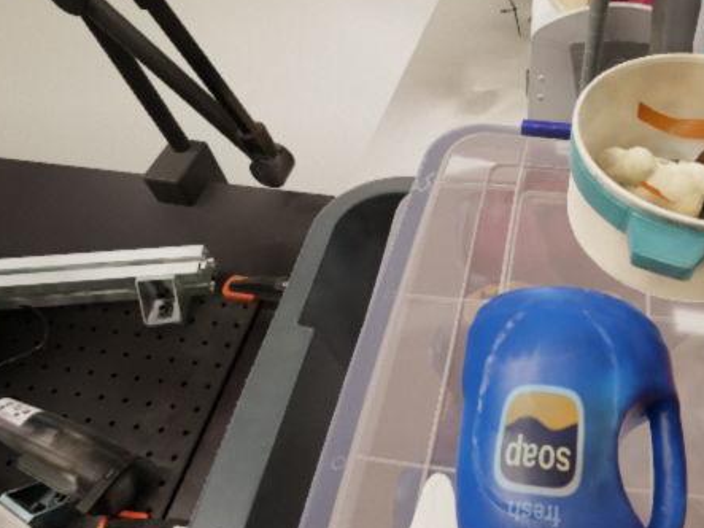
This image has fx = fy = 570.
Looking at this photo, what's the depth of pixel (131, 479)?
Answer: Somewhere near 0.562 m.
Depth check: which is nearer the camera, pixel (258, 314) or pixel (584, 213)?
Answer: Pixel (584, 213) is closer to the camera.
What's the distance from my viewpoint to pixel (67, 344)?
Answer: 0.721 m, roughly.
So is pixel (175, 218) further from the camera than 2 m, would you say? Return a boolean.
Answer: False
